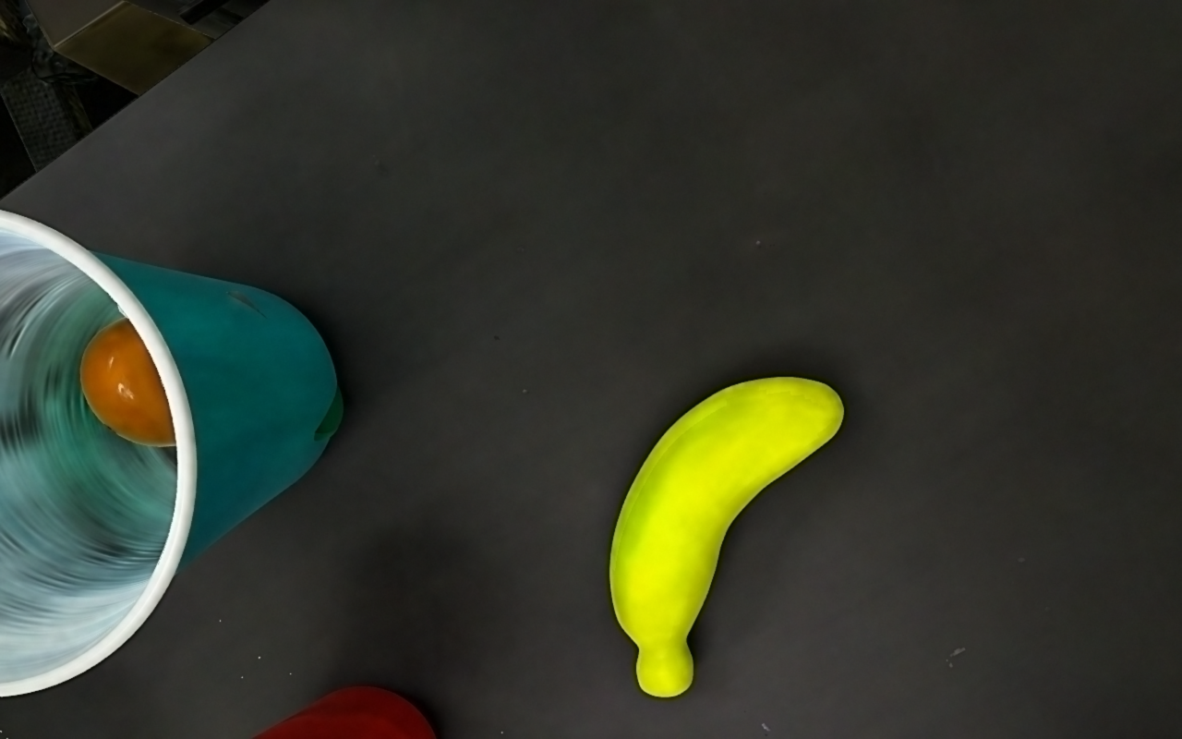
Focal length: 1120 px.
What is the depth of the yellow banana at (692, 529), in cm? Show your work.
Actual size ≈ 7.9 cm
Endpoints: (630, 637), (781, 377)
Size in the image = √((781 − 630)² + (637 − 377)²) = 301 px
Depth = focal length × actual size / size in the image = 1120 × 7.9 / 301 = 29.4 cm
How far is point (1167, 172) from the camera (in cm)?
28.6
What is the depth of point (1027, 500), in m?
0.30
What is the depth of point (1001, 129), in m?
0.29
